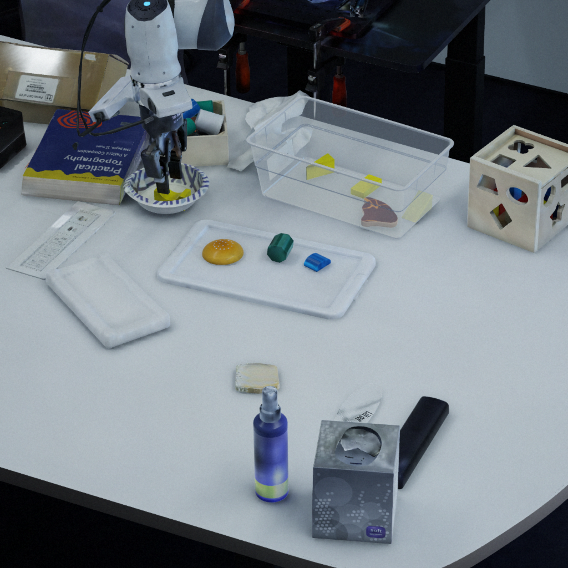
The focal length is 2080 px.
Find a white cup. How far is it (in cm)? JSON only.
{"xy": [202, 121], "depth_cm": 383.9}
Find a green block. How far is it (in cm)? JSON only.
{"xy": [282, 249], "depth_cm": 354.4}
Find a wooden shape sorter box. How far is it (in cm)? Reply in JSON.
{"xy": [523, 227], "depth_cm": 357.5}
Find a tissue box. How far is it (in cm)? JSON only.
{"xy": [358, 497], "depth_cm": 293.6}
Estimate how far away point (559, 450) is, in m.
3.147
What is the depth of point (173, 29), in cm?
352.8
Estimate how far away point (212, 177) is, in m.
3.807
